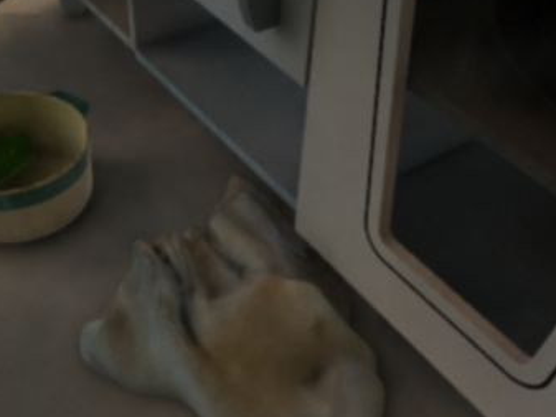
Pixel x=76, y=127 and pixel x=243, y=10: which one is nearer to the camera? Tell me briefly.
Pixel x=243, y=10, it seems.
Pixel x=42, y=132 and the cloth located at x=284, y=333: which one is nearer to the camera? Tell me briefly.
The cloth located at x=284, y=333, it seems.
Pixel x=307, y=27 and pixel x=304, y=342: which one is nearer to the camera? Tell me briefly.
Pixel x=307, y=27, it seems.
